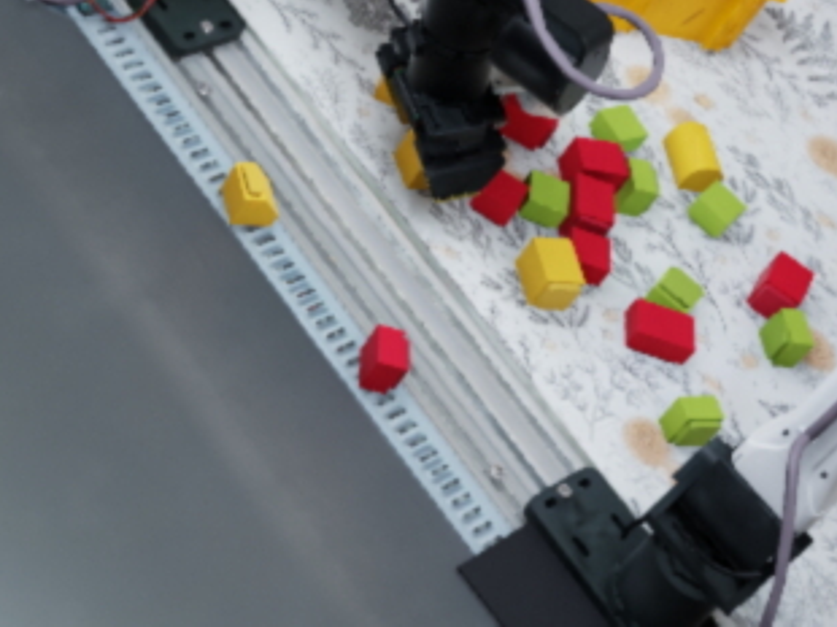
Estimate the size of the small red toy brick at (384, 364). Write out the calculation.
Actual span ≈ 4.6 cm
Opposite edges: (384, 324), (384, 393)
Span in the image = 393 - 324 = 69 px
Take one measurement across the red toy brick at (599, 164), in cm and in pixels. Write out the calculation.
Actual span ≈ 5.2 cm
Opposite edges: (562, 155), (628, 171)
Span in the image = √((628 - 562)² + (171 - 155)²) = 68 px
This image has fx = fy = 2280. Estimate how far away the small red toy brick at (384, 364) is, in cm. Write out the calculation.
Distance = focal length · actual span / span in the image = 2280 · 4.6 / 69 = 152.0 cm
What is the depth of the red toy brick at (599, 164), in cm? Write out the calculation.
Distance = focal length · actual span / span in the image = 2280 · 5.2 / 68 = 174.4 cm
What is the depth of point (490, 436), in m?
1.544
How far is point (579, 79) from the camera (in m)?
1.427
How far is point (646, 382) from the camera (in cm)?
163.6
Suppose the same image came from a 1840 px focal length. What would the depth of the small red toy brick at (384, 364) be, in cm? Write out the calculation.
Distance = focal length · actual span / span in the image = 1840 · 4.6 / 69 = 122.7 cm
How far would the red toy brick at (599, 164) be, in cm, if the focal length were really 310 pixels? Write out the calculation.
Distance = focal length · actual span / span in the image = 310 · 5.2 / 68 = 23.7 cm
